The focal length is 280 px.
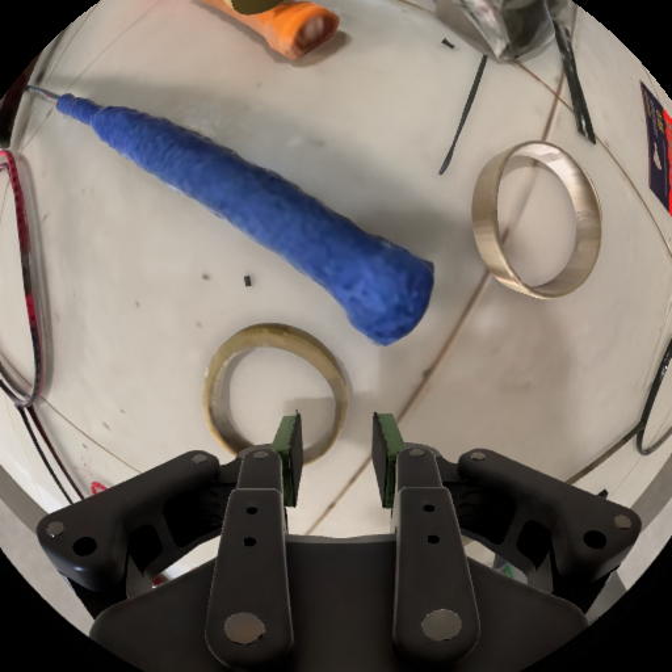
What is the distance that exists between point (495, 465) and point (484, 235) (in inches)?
3.99

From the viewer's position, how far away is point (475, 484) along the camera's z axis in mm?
66

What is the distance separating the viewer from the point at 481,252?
0.13m

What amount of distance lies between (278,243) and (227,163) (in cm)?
4.4

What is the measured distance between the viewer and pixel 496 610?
0.02 metres

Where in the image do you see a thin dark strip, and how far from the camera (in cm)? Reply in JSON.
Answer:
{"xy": [471, 97], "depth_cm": 10.0}

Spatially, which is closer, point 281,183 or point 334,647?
point 334,647

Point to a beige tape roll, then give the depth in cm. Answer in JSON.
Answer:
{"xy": [578, 193], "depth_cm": 10.8}

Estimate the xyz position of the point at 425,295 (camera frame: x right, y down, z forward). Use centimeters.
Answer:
(3.4, -1.5, 10.2)

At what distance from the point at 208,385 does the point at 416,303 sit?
114mm

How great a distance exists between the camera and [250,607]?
0.03 m

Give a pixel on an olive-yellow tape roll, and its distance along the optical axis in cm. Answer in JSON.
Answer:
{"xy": [219, 428], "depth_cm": 15.1}

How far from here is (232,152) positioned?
0.10 metres

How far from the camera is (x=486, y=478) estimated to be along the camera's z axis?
0.205 ft

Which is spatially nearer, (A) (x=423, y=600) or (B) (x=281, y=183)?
(A) (x=423, y=600)

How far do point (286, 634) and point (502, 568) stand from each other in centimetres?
39.0

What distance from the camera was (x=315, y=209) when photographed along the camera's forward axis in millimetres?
105

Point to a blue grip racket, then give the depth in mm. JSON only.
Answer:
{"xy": [340, 253], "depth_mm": 106}

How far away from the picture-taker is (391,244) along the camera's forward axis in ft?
0.36

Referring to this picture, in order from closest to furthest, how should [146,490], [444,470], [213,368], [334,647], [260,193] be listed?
[334,647] < [146,490] < [444,470] < [260,193] < [213,368]

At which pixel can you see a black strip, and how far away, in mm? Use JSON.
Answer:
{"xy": [584, 134], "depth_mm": 99}

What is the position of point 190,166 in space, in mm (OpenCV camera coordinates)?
(-62, -73, 95)
